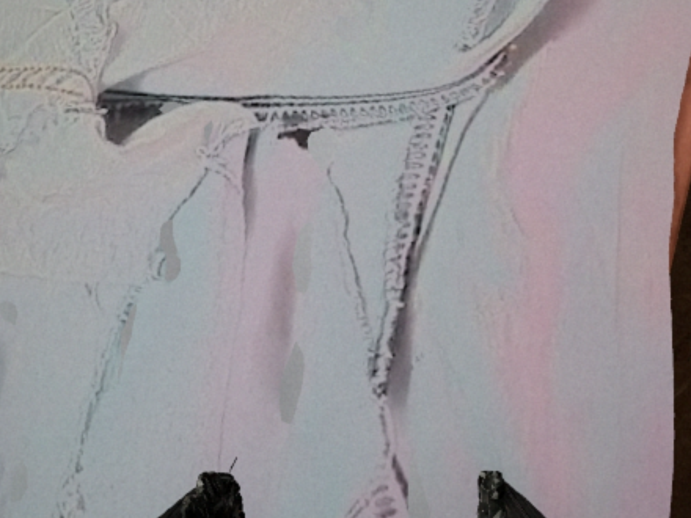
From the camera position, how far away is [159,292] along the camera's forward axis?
0.635 feet

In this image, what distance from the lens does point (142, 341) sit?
19.2 centimetres

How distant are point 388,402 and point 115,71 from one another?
148 mm

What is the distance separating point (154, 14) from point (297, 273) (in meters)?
0.106

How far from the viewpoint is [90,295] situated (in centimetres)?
19.8

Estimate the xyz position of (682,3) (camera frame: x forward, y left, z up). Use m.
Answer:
(0.172, -0.101, 0.076)

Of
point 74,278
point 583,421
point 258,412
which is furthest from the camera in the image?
point 74,278

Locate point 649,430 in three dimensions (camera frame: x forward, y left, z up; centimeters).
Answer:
(15.4, -8.6, -4.9)

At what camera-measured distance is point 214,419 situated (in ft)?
0.595

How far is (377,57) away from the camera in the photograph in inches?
7.48

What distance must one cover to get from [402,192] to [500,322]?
0.050m

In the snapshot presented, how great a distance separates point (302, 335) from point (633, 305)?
0.328ft

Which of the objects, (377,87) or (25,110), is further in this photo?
(25,110)

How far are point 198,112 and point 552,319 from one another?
0.135m

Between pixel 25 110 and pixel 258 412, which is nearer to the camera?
pixel 258 412

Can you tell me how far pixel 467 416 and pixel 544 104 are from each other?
0.098 metres

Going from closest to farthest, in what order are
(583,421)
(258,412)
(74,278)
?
(583,421)
(258,412)
(74,278)

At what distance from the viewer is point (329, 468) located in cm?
17.2

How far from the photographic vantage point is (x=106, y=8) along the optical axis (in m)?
0.215

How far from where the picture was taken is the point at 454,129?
181 mm

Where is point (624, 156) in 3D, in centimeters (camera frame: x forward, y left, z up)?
(16.7, -8.3, 3.0)

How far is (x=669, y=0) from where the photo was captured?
0.173 m

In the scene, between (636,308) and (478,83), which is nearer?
(636,308)
